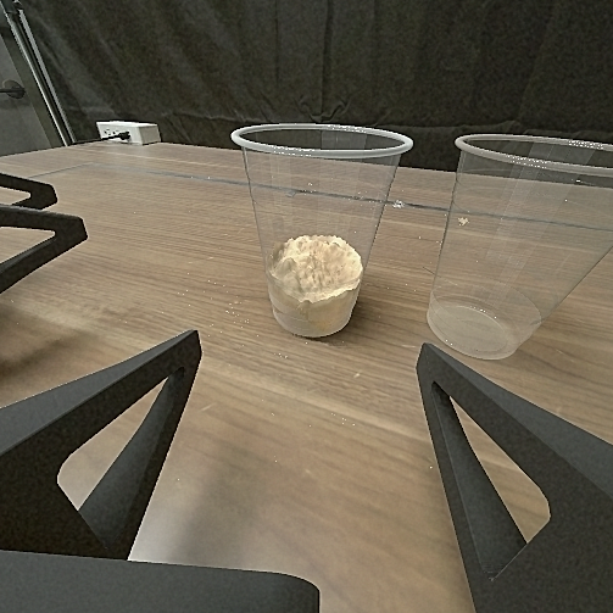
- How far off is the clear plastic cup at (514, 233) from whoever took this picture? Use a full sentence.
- From the viewpoint of this photo, the clear plastic cup at (514, 233) is 12.8 centimetres away.
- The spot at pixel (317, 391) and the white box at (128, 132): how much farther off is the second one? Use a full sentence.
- Taking the spot at pixel (317, 391) as the reference, the white box at (128, 132) is farther away by 52.0 centimetres.
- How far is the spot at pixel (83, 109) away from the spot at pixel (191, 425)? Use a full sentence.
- distance from the spot at pixel (83, 109) to the spot at pixel (191, 425) is roughly 105.3 centimetres
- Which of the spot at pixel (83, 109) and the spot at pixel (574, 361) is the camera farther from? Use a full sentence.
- Between the spot at pixel (83, 109) and the spot at pixel (574, 361), the more distant from the lens is the spot at pixel (83, 109).
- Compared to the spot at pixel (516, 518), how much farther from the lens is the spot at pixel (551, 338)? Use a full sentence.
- Along the optical axis, the spot at pixel (551, 338) is offset behind the spot at pixel (516, 518) by 8.0 centimetres.
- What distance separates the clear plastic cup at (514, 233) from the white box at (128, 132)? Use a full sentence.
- The white box at (128, 132) lies at a distance from the clear plastic cup at (514, 233) of about 90.9 centimetres.
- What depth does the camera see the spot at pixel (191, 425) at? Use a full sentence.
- From where the picture was taken, the spot at pixel (191, 425) is about 15.1 centimetres away.
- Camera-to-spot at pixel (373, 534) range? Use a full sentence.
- From the lens, the spot at pixel (373, 534) is about 12.2 centimetres away.
